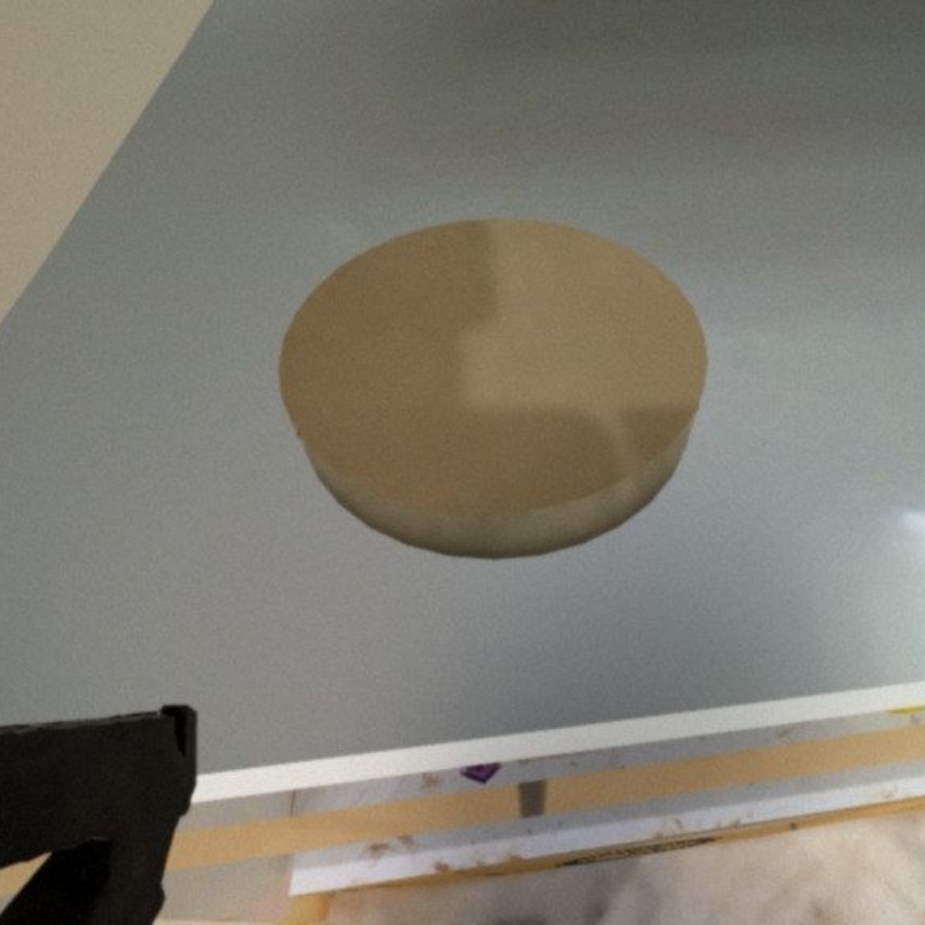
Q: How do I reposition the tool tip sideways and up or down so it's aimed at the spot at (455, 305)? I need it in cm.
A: Left: 2.7 centimetres and up: 6.5 centimetres
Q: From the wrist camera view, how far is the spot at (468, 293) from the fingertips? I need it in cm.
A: 12.1 centimetres
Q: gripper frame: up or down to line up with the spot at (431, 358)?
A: Up
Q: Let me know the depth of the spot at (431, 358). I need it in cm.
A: 14.4 centimetres
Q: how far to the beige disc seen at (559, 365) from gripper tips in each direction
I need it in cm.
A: Left: 0.2 centimetres, up: 4.9 centimetres and forward: 8.0 centimetres
